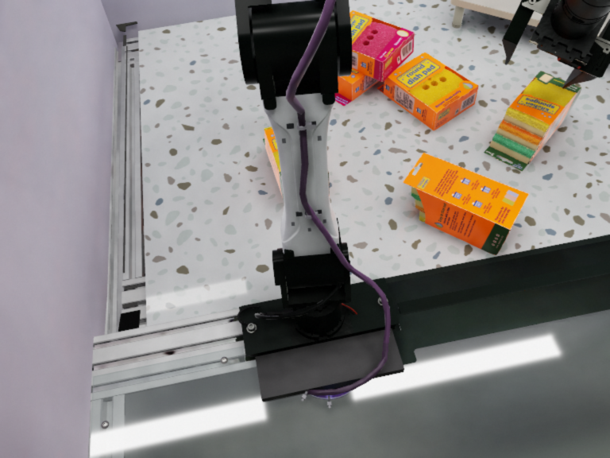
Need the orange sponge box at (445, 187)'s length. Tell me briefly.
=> Roughly 0.160 m.
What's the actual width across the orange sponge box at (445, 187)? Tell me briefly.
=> The orange sponge box at (445, 187): about 0.097 m.
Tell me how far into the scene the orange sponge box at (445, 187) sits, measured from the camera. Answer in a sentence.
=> The camera is 0.760 m from the orange sponge box at (445, 187).
